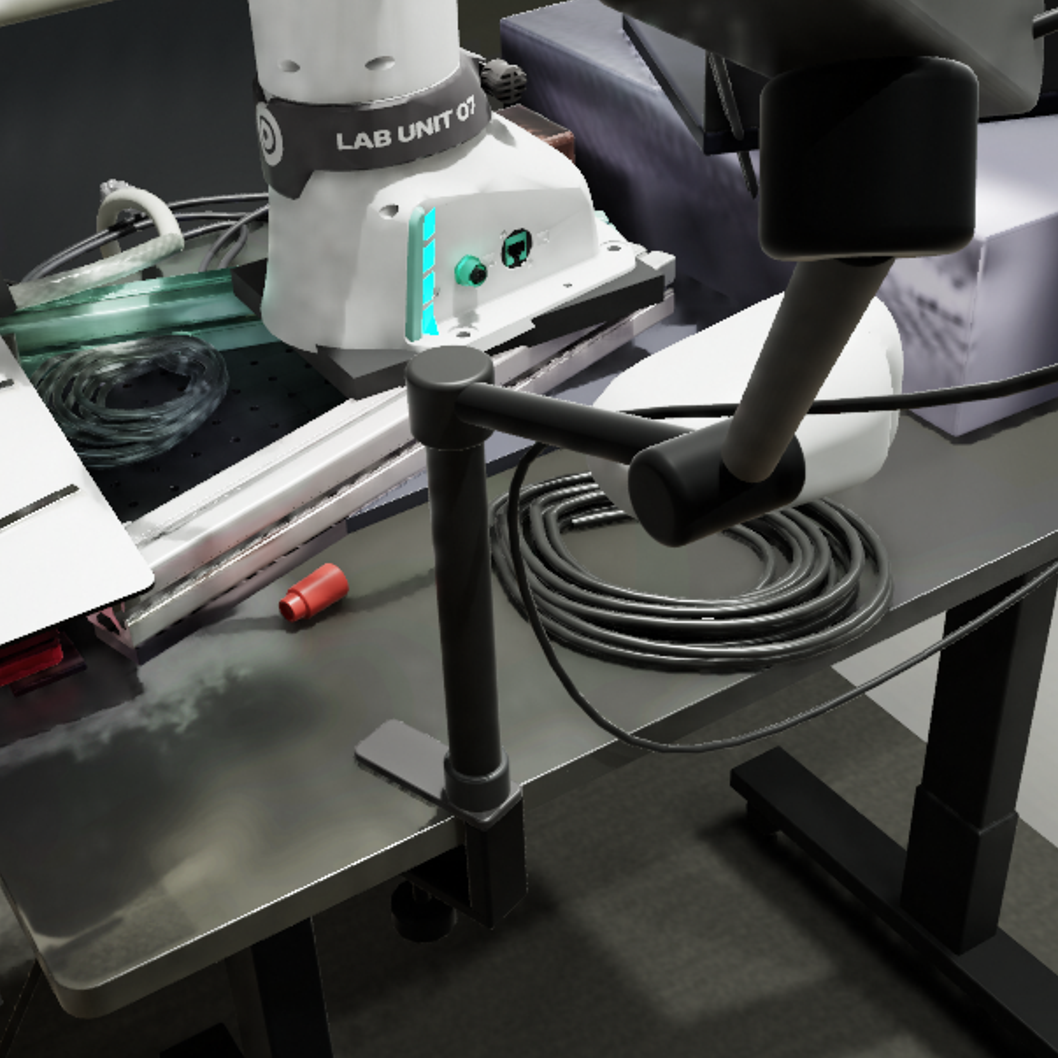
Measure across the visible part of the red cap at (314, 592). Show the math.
Actual size ≈ 3.7 cm
Opposite edges: (282, 614), (343, 574)
Size in pixels = √((343 - 282)² + (614 - 574)²) = 73 px
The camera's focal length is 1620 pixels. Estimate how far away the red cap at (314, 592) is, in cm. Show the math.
Depth = focal length × actual size / size in pixels = 1620 × 3.7 / 73 = 82.1 cm
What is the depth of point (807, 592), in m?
0.77
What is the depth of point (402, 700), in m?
0.76
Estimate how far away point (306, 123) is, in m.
0.85
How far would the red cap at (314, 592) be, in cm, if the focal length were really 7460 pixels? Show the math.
Depth = focal length × actual size / size in pixels = 7460 × 3.7 / 73 = 378.1 cm
